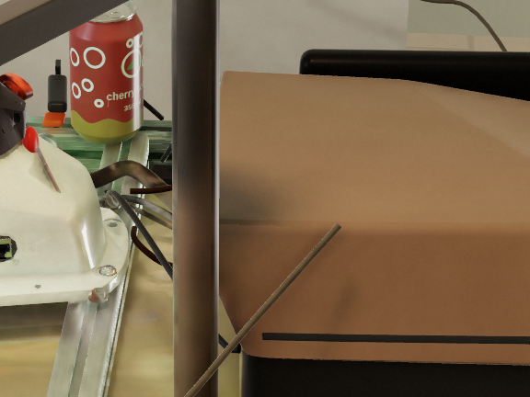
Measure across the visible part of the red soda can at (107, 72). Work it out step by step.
Actual span ≈ 6.4 cm
Endpoints: (69, 72), (143, 72)
Apparent span = 143 - 69 = 74 px
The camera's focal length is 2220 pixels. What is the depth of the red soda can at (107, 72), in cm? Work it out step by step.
Depth = focal length × actual span / apparent span = 2220 × 6.4 / 74 = 192.0 cm
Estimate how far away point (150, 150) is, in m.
1.963
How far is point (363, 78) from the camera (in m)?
1.741
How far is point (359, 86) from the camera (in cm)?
172.2
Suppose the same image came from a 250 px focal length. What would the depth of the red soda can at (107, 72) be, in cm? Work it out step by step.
Depth = focal length × actual span / apparent span = 250 × 6.4 / 74 = 21.6 cm
